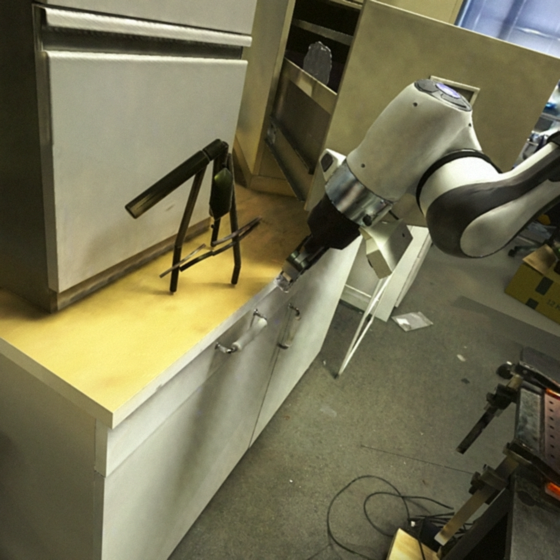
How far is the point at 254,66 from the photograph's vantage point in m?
1.139

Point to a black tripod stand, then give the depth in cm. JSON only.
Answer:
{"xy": [139, 204], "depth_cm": 50.1}

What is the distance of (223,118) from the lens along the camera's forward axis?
698 mm

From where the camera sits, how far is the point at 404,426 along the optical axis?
1751 mm

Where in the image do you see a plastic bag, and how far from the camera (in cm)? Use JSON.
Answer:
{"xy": [409, 319], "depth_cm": 244.4}

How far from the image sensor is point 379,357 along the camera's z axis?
209.1 cm

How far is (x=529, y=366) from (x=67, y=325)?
0.827 meters

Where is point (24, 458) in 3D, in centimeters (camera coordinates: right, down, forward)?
(-38.9, 27.1, 65.1)

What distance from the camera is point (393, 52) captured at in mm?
596

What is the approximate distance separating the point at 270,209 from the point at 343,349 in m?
1.226

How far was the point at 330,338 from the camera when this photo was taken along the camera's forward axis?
6.961 feet

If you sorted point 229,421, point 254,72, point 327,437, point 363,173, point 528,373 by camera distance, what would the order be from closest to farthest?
1. point 363,173
2. point 528,373
3. point 229,421
4. point 254,72
5. point 327,437

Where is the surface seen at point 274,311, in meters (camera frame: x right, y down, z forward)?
(-0.011, 0.070, 0.931)

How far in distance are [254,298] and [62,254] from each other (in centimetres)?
30.0

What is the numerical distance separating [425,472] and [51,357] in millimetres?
1490

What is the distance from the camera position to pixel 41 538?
2.489 ft

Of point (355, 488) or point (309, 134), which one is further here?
point (355, 488)

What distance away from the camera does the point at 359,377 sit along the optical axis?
76.31 inches

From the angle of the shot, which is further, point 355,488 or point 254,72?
point 355,488
